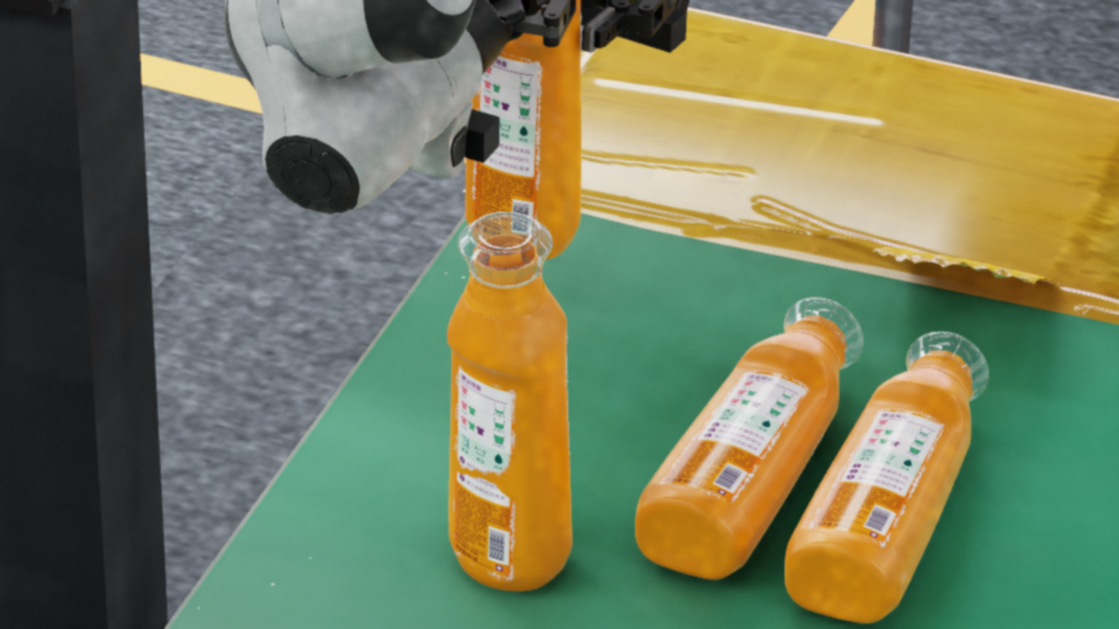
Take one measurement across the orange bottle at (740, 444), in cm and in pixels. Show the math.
Physical size ≈ 8.5 cm
Edges: (698, 417), (796, 480)
Size in the image = sqrt((796 - 698)^2 + (480 - 417)^2) = 117 px
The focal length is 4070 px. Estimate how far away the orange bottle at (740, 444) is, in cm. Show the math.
Depth = focal length * physical size / size in the image = 4070 * 8.5 / 117 = 295.7 cm
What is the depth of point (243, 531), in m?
2.93
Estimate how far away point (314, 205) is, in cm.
276.5
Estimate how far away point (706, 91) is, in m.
3.42
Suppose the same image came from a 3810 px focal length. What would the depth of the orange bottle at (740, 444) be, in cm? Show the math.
Depth = focal length * physical size / size in the image = 3810 * 8.5 / 117 = 276.8 cm
